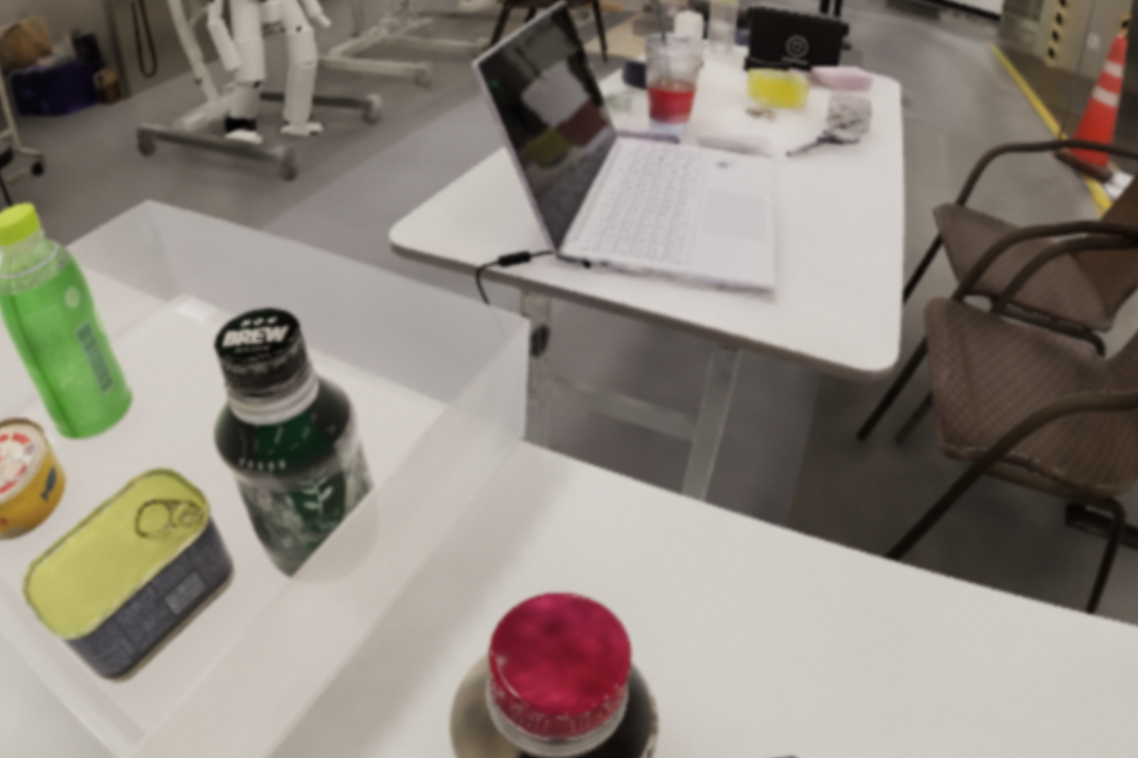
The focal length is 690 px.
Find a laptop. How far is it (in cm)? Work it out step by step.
Pixel: (548, 138)
Endpoints: (472, 61), (773, 293)
Apparent size = sqrt((773 - 472)^2 + (293 - 61)^2) = 380 px
Real size: about 39.0 cm
Depth = focal length * real size / apparent size = 690 * 39.0 / 380 = 70.8 cm
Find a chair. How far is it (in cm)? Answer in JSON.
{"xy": [980, 388], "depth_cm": 97.5}
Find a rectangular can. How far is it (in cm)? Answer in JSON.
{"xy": [117, 602], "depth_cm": 24.3}
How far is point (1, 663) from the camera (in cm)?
25.8
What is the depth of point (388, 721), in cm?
26.2
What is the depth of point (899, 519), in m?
1.25
